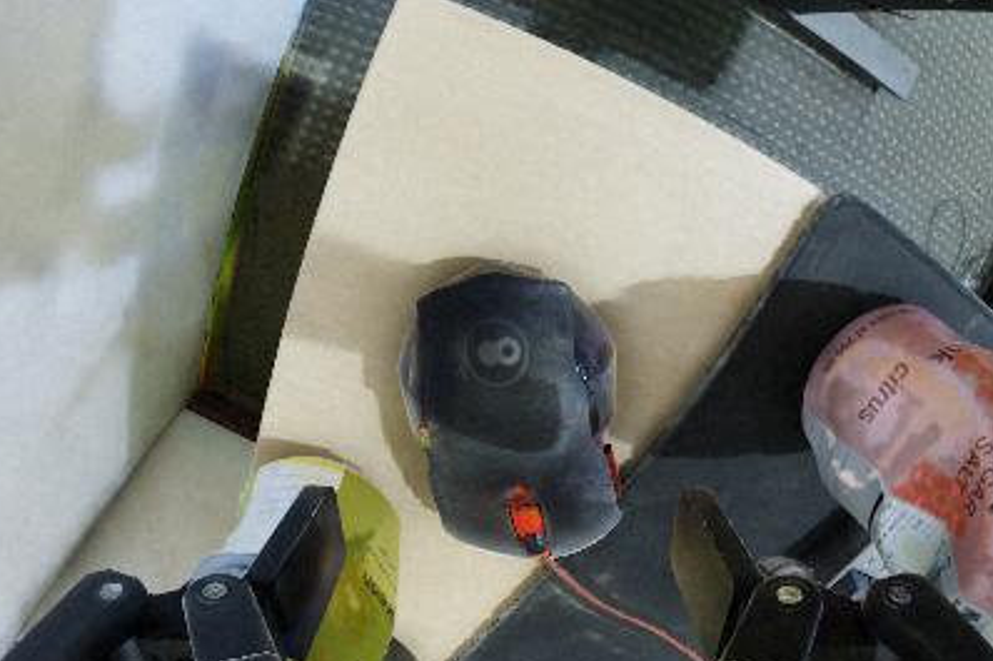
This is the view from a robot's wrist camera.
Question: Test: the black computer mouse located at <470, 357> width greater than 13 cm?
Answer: no

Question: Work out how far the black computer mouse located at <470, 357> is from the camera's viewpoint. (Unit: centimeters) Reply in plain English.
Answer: Relative to the camera, the black computer mouse located at <470, 357> sits at a depth of 15.3 cm.

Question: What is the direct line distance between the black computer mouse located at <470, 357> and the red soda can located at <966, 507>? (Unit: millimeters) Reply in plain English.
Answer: A string stretched from the black computer mouse located at <470, 357> to the red soda can located at <966, 507> would measure 139 mm.

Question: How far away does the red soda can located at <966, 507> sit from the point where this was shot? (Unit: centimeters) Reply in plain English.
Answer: In this image, the depth of the red soda can located at <966, 507> is roughly 10.2 cm.

